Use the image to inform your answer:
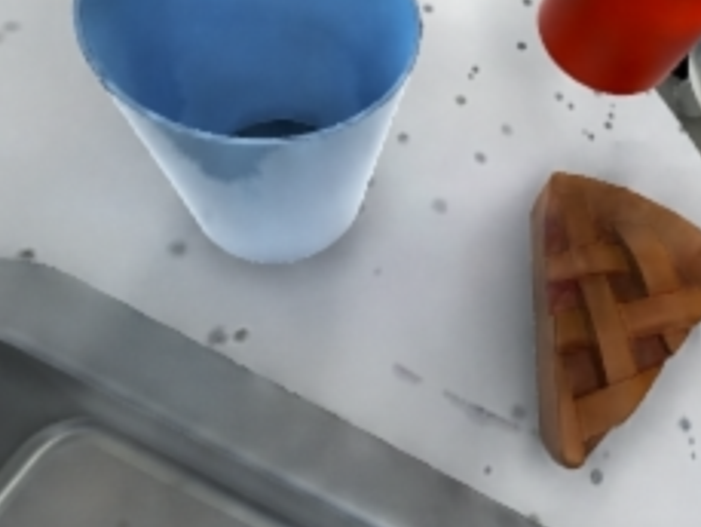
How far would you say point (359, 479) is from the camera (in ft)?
0.438

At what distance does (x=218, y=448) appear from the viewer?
0.446ft

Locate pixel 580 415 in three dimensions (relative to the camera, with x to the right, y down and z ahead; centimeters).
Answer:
(5.2, 3.2, 12.4)

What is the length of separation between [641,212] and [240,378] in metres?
0.100

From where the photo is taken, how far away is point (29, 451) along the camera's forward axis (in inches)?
7.96

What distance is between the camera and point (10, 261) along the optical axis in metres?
0.147

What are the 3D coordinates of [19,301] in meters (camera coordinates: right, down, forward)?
(-0.058, 0.004, 0.144)

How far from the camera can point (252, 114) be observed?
15.3 cm

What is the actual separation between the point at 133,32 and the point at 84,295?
0.197ft

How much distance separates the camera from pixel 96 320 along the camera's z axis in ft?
0.470

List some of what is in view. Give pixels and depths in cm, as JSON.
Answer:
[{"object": "blue cup", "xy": [185, 35], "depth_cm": 11.9}]

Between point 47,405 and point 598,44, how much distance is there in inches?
6.43

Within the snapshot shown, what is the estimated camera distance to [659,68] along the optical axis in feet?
0.344

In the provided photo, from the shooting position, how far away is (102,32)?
9.6 centimetres
